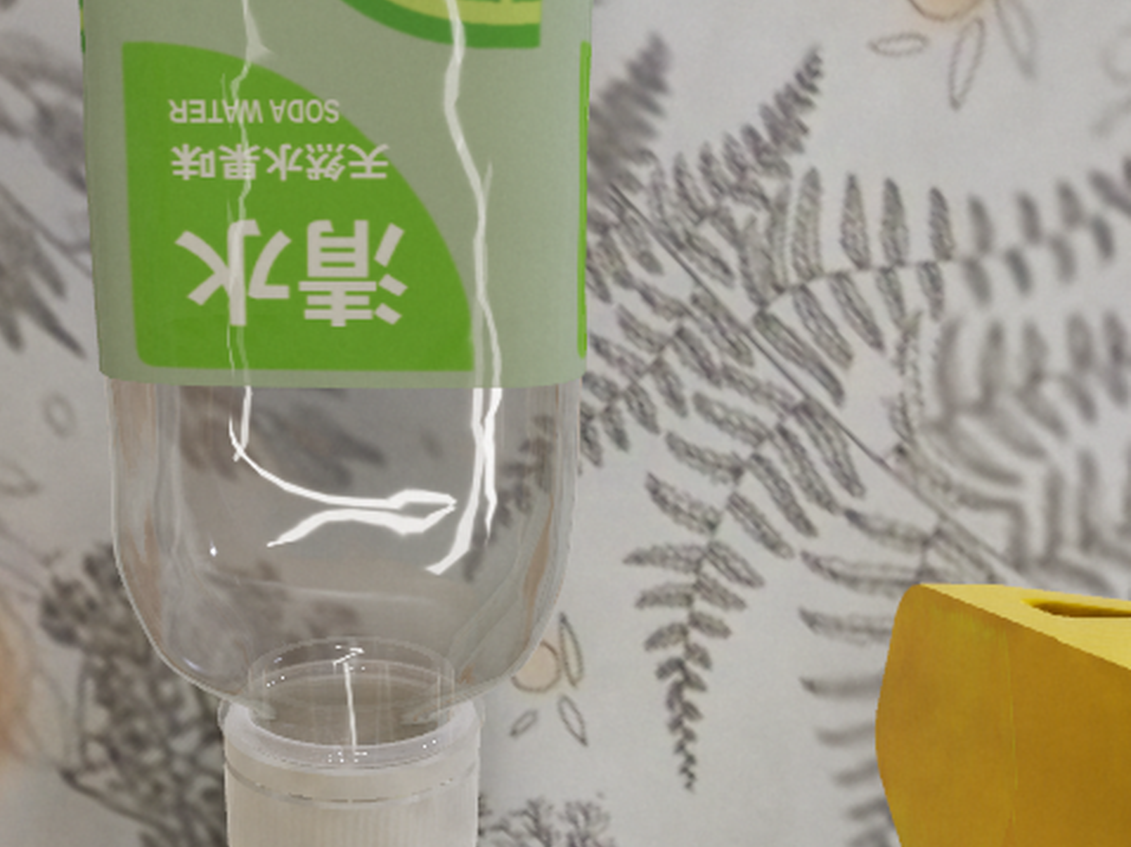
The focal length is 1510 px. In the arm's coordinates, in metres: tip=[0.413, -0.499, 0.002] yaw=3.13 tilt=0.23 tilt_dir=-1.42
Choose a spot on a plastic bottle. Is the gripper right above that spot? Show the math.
Plastic bottle: pixel (419, 266)
Where the gripper would land: (363, 507)
Error right in the picture ≈ 0.005 m
Error up in the picture ≈ 0.023 m
Picture right, in the arm's axes = (cos(yaw), sin(yaw)) = (cos(3.13), sin(3.13)) = (-1.000, 0.012)
Picture up, in the arm's axes = (-sin(yaw), cos(yaw)) = (-0.012, -1.000)
Move = error right * picture right + error up * picture up = 0.005 * (-1.000, 0.012) + 0.023 * (-0.012, -1.000) = (-0.005, -0.023) m
Goal = tip + move = (0.413, -0.499) + (-0.005, -0.023) = (0.408, -0.522) m
Distance to move = sqrt((-0.005)^2 + (-0.023)^2) = 0.024 m
Lined up (within 0.02 m)? 0.024 >= 0.02, so no
